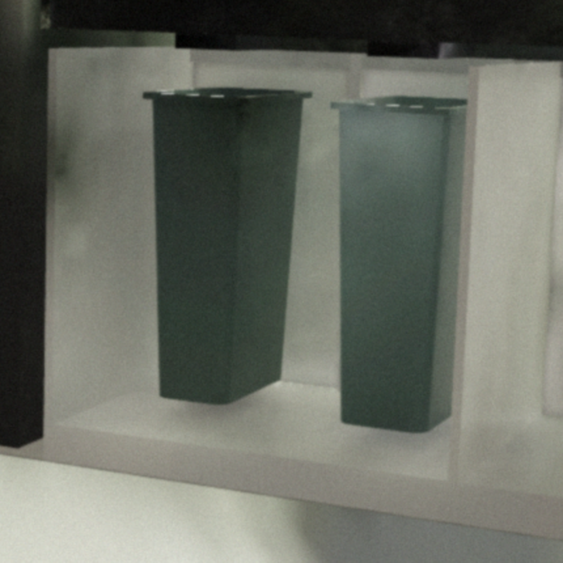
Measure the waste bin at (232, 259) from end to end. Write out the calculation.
Physical span ≈ 62.2 cm
Endpoints: (227, 88), (227, 404)
Span in pixels = 404 - 88 = 316 px
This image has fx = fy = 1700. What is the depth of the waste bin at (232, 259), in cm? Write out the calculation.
Distance = focal length · physical span / span in pixels = 1700 · 62.2 / 316 = 334.6 cm
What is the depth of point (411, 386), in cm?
314.5
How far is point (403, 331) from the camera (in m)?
3.133
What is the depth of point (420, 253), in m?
3.094
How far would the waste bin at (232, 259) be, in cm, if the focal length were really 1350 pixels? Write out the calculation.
Distance = focal length · physical span / span in pixels = 1350 · 62.2 / 316 = 265.7 cm
